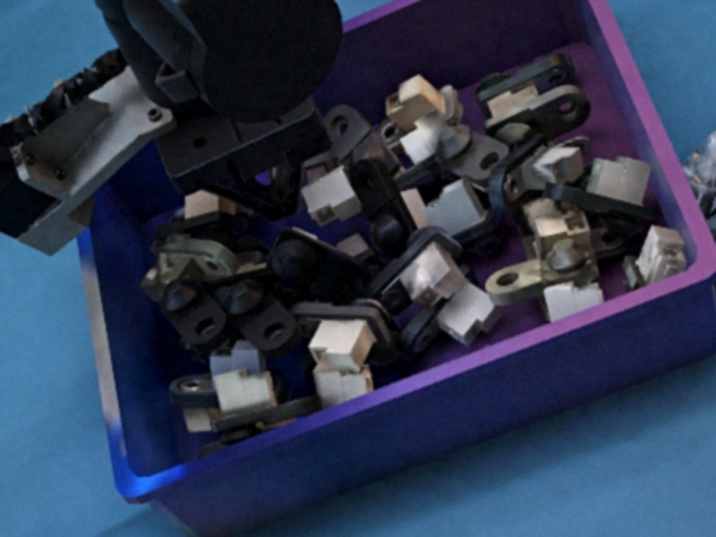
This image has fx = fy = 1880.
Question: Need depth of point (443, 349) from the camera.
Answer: 80.2 cm

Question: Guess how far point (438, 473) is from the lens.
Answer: 77.3 cm

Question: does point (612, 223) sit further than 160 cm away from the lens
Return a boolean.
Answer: false

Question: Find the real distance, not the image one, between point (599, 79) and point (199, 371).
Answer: 22.5 cm

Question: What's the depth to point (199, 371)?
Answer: 84.9 cm

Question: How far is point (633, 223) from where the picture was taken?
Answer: 77.5 cm

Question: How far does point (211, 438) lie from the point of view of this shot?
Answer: 82.5 cm

